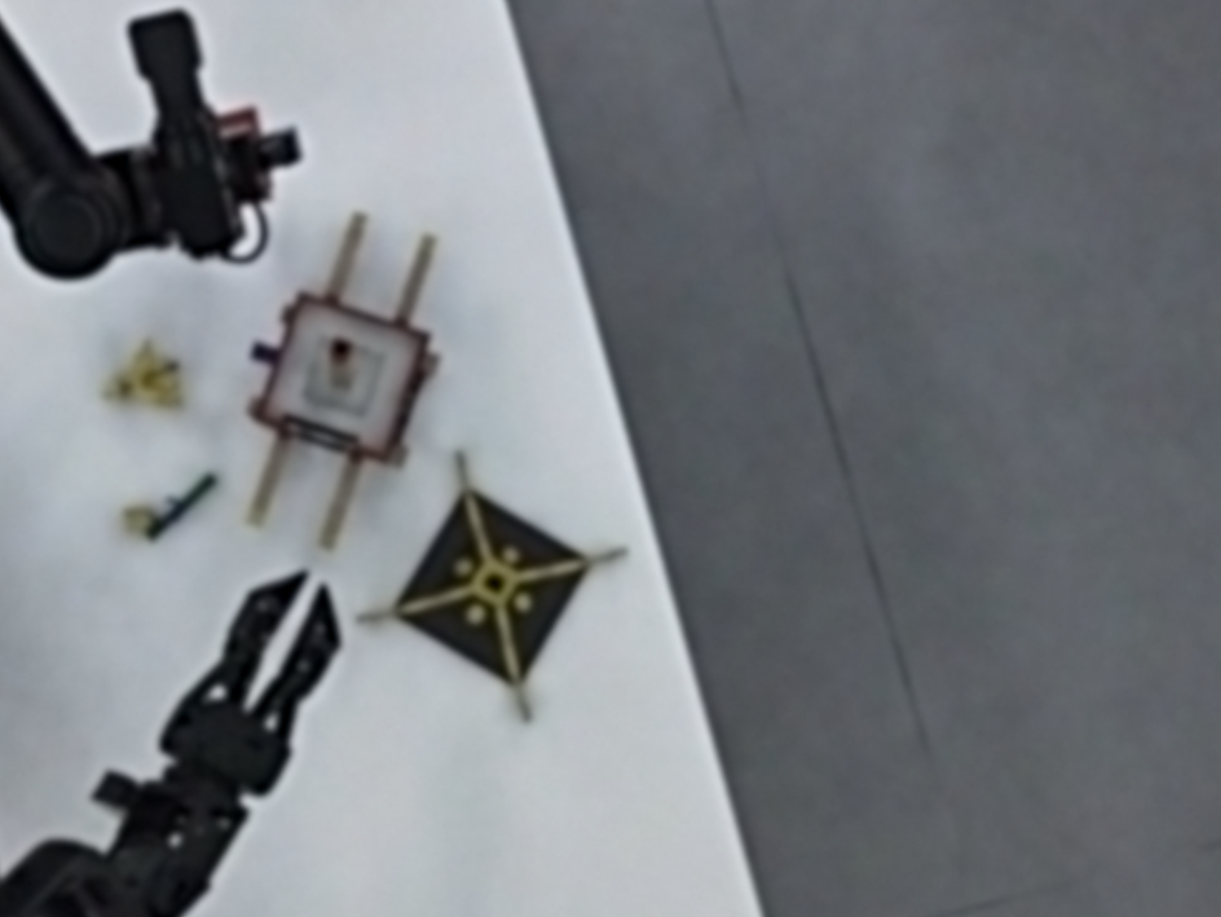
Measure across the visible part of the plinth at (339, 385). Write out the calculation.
Physical size ≈ 11.8 cm
Edges: (319, 446), (364, 312)
Size in the image = sqrt((364 - 319)^2 + (446 - 312)^2) = 141 px
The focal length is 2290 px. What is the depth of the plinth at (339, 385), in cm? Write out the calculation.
Distance = focal length * physical size / size in the image = 2290 * 11.8 / 141 = 191.6 cm
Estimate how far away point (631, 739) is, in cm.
194.7
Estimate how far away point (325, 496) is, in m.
1.96
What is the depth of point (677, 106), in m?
2.90
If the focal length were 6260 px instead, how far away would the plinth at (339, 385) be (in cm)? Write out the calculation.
Distance = focal length * physical size / size in the image = 6260 * 11.8 / 141 = 523.9 cm
